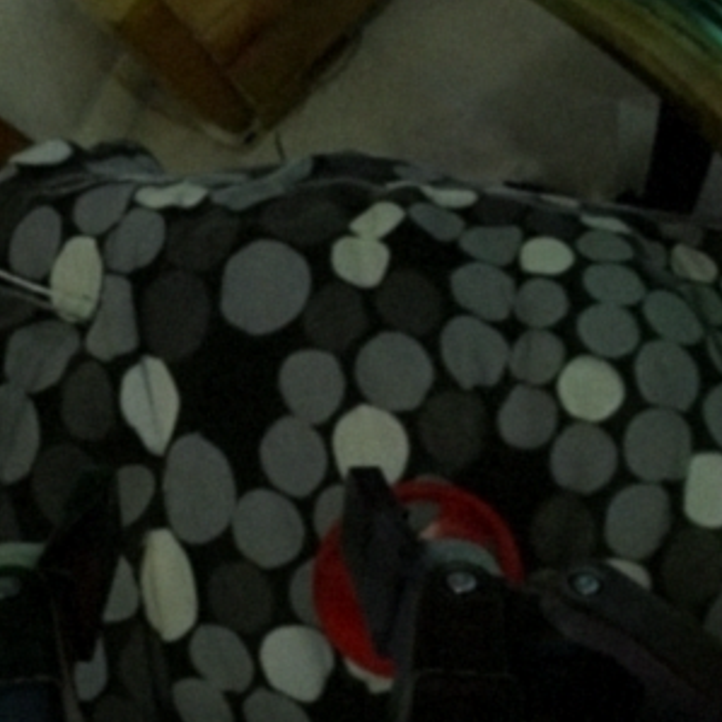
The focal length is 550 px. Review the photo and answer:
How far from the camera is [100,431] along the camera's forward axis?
44.1 centimetres

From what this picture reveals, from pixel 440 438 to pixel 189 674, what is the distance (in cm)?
24.6

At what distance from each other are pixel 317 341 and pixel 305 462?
0.085m

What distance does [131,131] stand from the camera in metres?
1.711

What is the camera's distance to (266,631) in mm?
337

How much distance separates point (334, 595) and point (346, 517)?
0.777ft

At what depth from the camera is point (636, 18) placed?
0.374 m

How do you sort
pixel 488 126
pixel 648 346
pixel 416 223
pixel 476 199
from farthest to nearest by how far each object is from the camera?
pixel 488 126, pixel 476 199, pixel 416 223, pixel 648 346

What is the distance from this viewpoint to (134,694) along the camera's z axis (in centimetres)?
35.4

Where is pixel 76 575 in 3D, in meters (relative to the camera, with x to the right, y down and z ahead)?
(-0.041, 0.035, 0.072)

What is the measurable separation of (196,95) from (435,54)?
27.08 inches

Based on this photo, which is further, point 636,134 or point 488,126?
point 488,126

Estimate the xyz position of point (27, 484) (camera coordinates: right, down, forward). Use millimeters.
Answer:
(-300, 125, 435)

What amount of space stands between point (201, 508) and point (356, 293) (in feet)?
0.628

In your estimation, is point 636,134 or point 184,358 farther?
point 636,134

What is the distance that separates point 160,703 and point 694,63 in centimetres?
64.9

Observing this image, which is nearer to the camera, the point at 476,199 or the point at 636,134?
the point at 476,199

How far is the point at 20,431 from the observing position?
1.465 ft

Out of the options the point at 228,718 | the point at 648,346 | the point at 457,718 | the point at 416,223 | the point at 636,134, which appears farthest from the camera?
the point at 636,134

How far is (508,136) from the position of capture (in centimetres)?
124.4

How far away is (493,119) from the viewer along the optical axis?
4.156 ft

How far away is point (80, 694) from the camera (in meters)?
0.371

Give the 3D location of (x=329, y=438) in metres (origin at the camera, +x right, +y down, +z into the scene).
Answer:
(-0.020, 0.051, 0.362)
